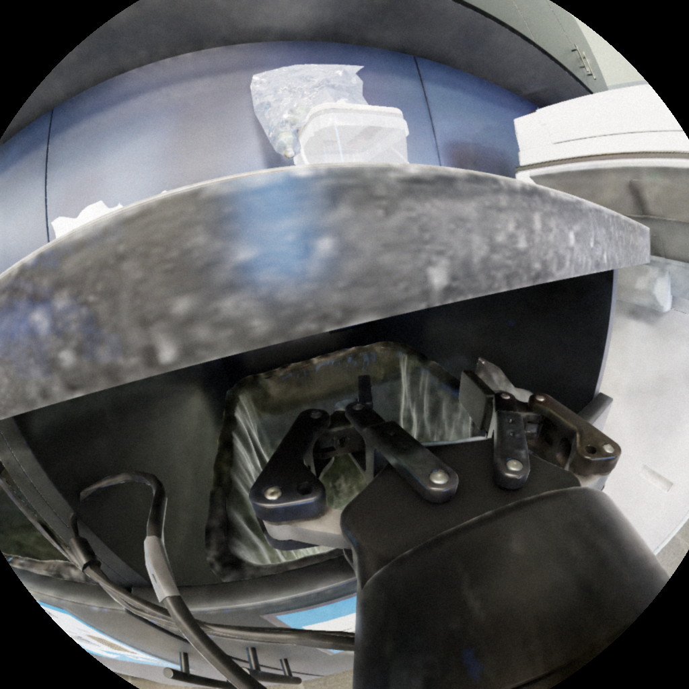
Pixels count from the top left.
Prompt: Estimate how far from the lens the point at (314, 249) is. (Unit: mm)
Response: Seen from the camera, the point at (314, 249) lies at a depth of 49 mm.

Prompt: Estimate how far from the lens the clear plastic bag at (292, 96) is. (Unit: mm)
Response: Seen from the camera, the clear plastic bag at (292, 96) lies at a depth of 385 mm.

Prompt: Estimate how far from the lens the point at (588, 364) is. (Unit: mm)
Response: Seen from the camera, the point at (588, 364) lies at a depth of 211 mm.

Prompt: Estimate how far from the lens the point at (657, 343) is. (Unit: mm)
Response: Seen from the camera, the point at (657, 343) lies at a depth of 288 mm.

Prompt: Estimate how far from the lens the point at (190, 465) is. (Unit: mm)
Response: Seen from the camera, the point at (190, 465) lies at a depth of 261 mm.

